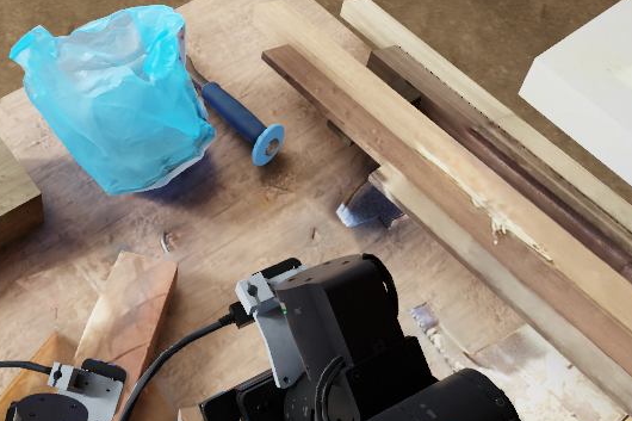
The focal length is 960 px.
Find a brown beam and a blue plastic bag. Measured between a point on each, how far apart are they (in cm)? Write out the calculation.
Brown beam: at (605, 357), depth ≈ 97.9 cm
Blue plastic bag: at (129, 110), depth ≈ 105.3 cm
Gap across the image ≈ 55.2 cm
Depth gap = 105.3 − 97.9 = 7.4 cm
Straight-line distance = √(gap across the image² + depth gap²) = √(55.2² + 7.4²) = 55.7 cm
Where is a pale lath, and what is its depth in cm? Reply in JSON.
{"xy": [367, 25], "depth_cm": 129.8}
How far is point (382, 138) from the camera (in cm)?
113.7
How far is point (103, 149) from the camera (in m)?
1.064
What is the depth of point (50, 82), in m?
1.047
